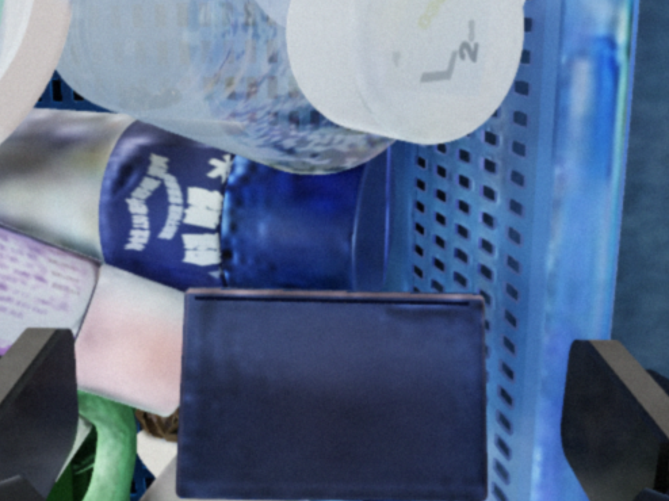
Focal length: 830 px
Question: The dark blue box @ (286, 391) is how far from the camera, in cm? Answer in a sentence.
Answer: From the viewpoint of this photo, the dark blue box @ (286, 391) is 14.6 centimetres away.

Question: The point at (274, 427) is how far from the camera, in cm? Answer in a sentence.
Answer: From the viewpoint of this photo, the point at (274, 427) is 14.5 centimetres away.

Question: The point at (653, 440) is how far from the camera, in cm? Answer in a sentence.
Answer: From the viewpoint of this photo, the point at (653, 440) is 11.1 centimetres away.

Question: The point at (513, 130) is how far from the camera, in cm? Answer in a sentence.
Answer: From the viewpoint of this photo, the point at (513, 130) is 21.4 centimetres away.

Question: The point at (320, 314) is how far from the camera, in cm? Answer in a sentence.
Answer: From the viewpoint of this photo, the point at (320, 314) is 14.8 centimetres away.

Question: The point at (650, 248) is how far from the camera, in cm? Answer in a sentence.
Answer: From the viewpoint of this photo, the point at (650, 248) is 30.9 centimetres away.

